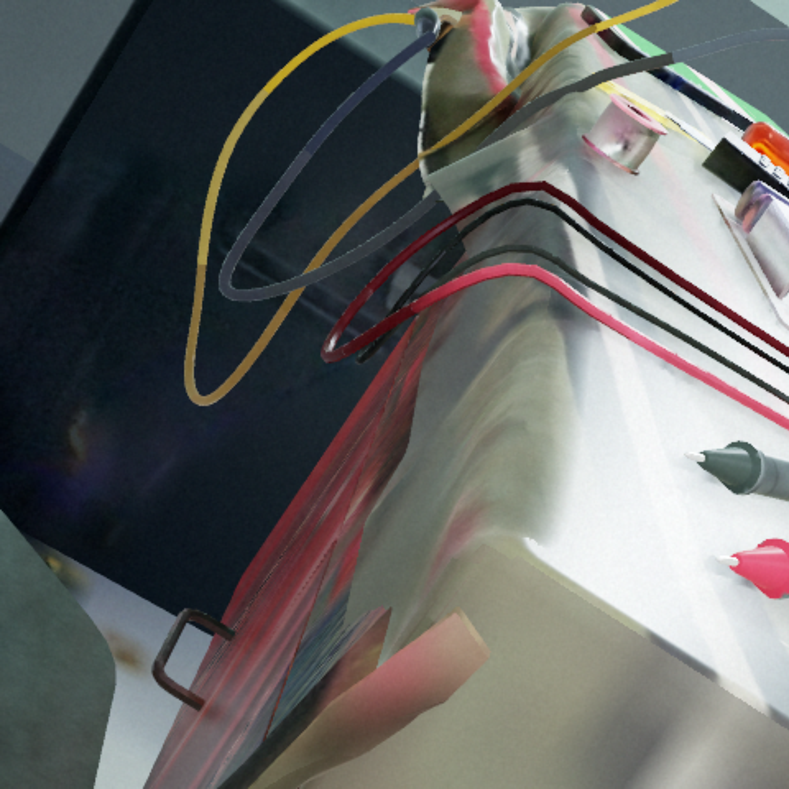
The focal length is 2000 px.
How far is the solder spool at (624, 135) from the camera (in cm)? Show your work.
Actual size ≈ 2.6 cm
Opposite edges: (598, 116), (649, 152)
Size in the image = √((649 − 598)² + (152 − 116)²) = 62 px
Distance from the camera = focal length × actual size / size in the image = 2000 × 2.6 / 62 = 83.9 cm
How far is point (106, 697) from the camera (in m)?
0.963
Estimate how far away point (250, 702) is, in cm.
55.5
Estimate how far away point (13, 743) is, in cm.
88.5
